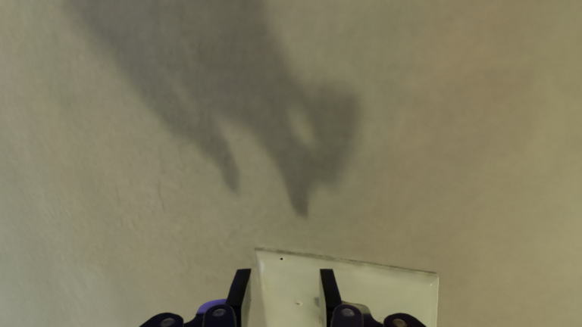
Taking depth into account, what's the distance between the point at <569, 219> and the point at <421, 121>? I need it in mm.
~85 millimetres
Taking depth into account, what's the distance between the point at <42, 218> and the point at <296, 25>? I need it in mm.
~353 millimetres
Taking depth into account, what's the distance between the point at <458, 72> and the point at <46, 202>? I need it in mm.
~395 millimetres
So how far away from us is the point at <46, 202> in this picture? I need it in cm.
Around 32.6 centimetres.
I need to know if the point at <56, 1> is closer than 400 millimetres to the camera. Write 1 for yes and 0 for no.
1
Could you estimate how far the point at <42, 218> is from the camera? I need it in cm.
33.9 centimetres from the camera.
